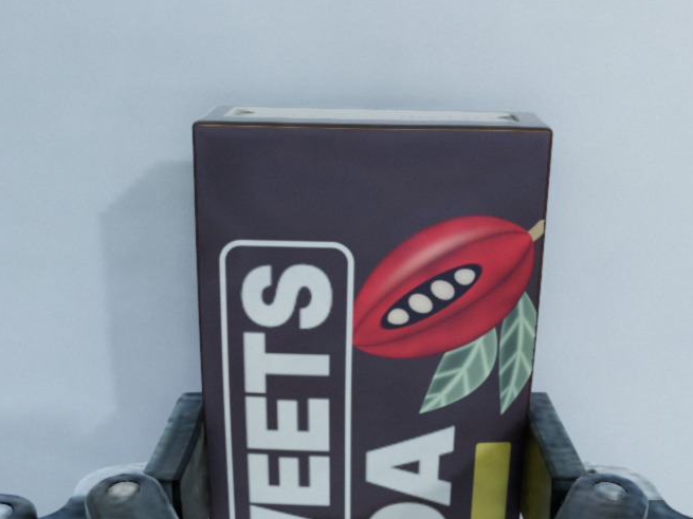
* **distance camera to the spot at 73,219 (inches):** 8.1
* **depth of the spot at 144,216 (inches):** 8.1
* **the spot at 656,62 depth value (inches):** 7.7
